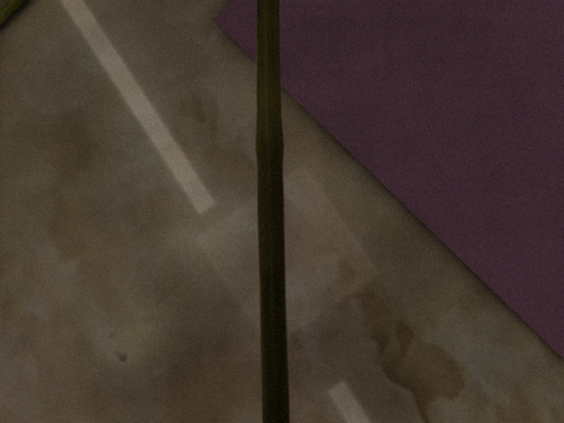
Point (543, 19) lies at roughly 0.25m from the camera.
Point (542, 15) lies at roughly 0.25m from the camera.
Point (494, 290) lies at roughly 0.24m from the camera.
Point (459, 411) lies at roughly 0.24m from the camera.
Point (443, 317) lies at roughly 0.24m from the camera.
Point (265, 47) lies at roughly 0.09m from the camera.
